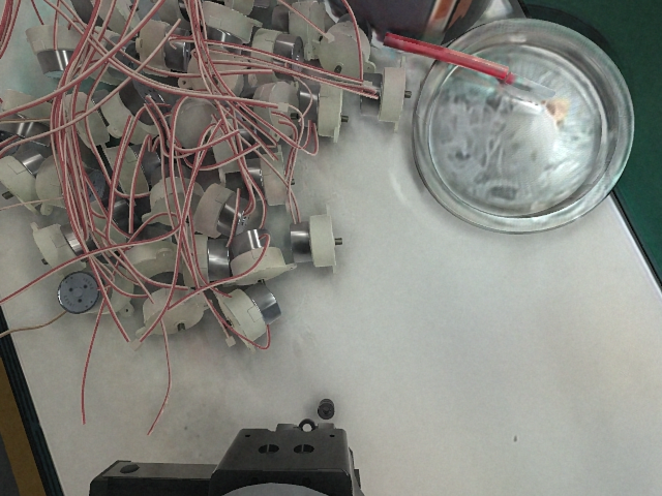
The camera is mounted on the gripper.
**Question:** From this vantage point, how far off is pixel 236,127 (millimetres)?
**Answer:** 171 millimeters

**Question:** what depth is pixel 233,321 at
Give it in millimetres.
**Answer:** 195 millimeters

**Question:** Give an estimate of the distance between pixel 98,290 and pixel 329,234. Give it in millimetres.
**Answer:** 133 millimeters

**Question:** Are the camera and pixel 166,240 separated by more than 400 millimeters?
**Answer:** no

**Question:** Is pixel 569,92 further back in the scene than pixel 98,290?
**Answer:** yes

